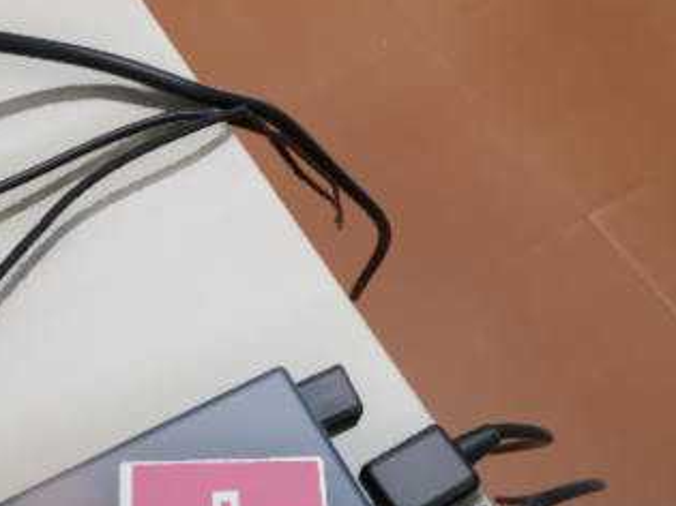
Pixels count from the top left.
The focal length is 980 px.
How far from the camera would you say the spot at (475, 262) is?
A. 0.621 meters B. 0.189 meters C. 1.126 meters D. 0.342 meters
C.
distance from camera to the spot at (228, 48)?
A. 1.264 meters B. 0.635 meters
A.
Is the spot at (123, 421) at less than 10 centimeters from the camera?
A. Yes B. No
B.
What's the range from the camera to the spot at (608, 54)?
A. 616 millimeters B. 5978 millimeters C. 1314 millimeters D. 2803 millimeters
C.
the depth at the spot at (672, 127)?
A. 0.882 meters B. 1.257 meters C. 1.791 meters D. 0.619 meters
B.
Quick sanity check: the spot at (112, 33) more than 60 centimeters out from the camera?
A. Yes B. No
B.
